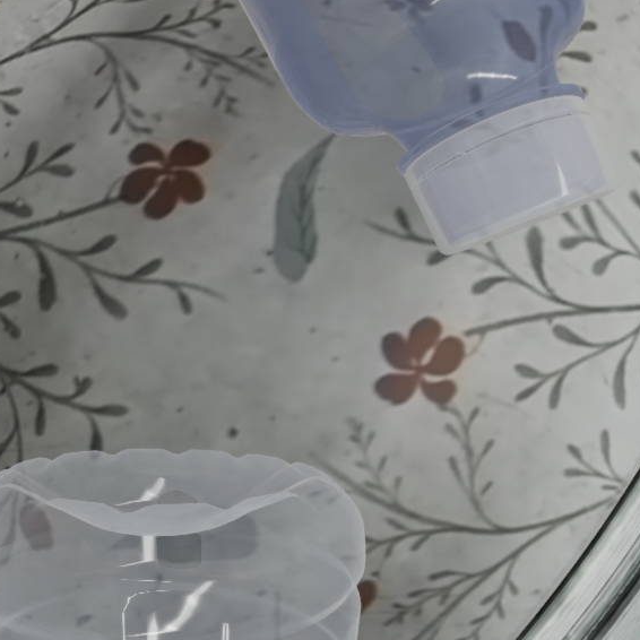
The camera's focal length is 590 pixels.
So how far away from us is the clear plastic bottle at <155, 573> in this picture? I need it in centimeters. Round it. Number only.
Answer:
5
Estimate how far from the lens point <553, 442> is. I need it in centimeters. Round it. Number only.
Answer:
12
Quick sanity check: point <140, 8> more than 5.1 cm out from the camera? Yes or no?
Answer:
Yes.
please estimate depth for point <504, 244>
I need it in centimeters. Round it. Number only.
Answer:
12
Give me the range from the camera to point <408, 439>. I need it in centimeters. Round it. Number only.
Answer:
12
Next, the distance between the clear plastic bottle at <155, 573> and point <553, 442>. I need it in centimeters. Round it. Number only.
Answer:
9
